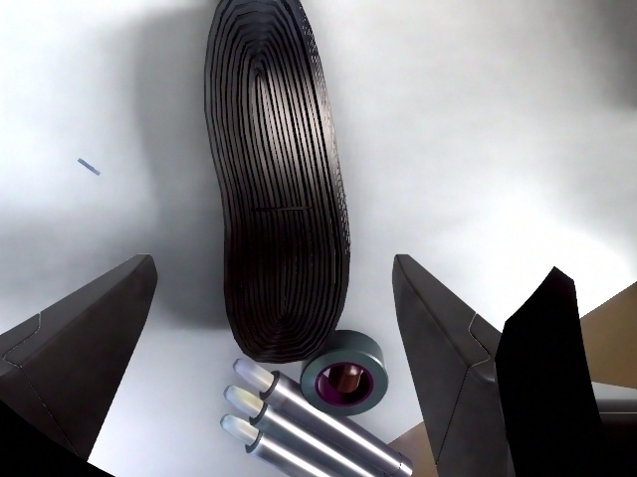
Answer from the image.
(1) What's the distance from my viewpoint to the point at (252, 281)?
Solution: The camera is 0.151 meters from the point at (252, 281).
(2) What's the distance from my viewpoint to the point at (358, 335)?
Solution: The camera is 0.195 meters from the point at (358, 335).
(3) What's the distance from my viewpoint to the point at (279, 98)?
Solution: The camera is 0.125 meters from the point at (279, 98).
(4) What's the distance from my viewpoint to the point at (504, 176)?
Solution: The camera is 0.165 meters from the point at (504, 176).
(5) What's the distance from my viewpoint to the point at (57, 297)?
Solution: The camera is 0.192 meters from the point at (57, 297).
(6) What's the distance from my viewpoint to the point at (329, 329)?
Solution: The camera is 0.159 meters from the point at (329, 329).
